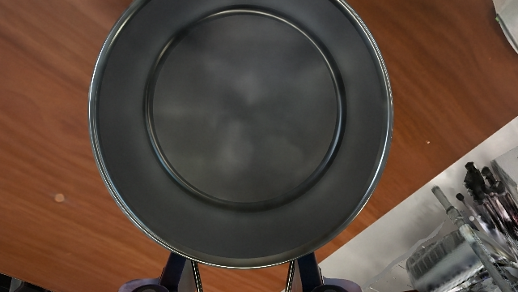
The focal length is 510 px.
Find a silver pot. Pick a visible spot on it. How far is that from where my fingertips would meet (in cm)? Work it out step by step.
Where the fingertips would meet: pixel (244, 260), depth ≈ 18.9 cm
Silver pot: pixel (210, 149), depth ≈ 22.5 cm
Ahead = object depth − fingertip depth = 22.5 − 18.9 = 3.6 cm
Right of the fingertips ≈ -1.6 cm
Down from the fingertips ≈ -4.1 cm
Total distance = √(ahead² + right² + down²) = √(3.6² + (-1.6)² + (-4.1)²) = 5.7 cm
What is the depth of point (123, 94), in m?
0.186
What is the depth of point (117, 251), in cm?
32.9
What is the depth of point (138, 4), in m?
0.153
